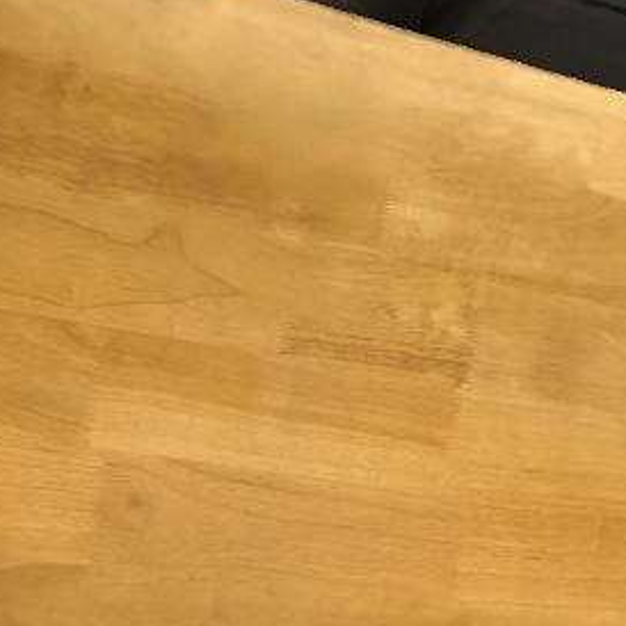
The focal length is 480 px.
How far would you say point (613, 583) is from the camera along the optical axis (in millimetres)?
370

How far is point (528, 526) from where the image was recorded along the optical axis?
35.3 cm

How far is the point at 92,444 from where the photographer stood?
28.5cm

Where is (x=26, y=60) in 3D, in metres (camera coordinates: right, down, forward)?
(-0.170, -0.147, 0.277)

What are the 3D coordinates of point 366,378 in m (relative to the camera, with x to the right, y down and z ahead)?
(0.034, 0.046, 0.325)

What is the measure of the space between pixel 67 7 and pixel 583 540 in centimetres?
49.9

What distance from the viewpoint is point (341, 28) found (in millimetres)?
319

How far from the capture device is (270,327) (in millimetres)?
310

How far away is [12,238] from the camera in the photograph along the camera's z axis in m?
0.275

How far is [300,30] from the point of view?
0.313 meters

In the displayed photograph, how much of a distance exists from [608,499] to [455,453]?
0.130m

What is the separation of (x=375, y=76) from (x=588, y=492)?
1.090ft

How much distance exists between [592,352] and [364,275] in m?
0.181

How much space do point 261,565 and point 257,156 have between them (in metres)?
0.269

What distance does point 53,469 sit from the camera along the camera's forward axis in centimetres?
28.0

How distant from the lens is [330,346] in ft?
1.046

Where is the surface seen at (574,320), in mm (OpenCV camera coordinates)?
(184, 8, 359)
